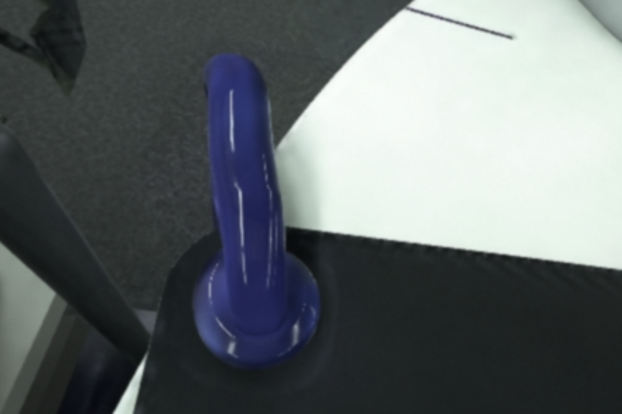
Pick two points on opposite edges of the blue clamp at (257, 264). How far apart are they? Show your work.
True size ≈ 6.5 cm
Opposite edges: (253, 370), (266, 86)
Size in the image = √((266 − 253)² + (370 − 86)²) = 284 px
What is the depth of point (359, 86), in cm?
14.3
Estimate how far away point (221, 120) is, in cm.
8.4
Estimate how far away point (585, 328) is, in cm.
11.3
